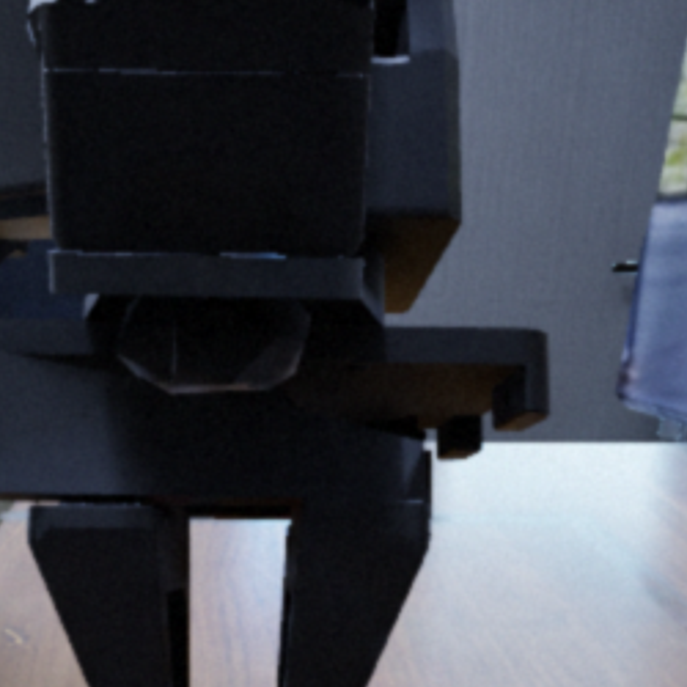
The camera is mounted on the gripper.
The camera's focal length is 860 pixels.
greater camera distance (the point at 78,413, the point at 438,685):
The point at 438,685.
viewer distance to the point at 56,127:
0.065m.
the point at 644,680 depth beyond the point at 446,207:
0.322m.
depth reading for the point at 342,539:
0.126m.
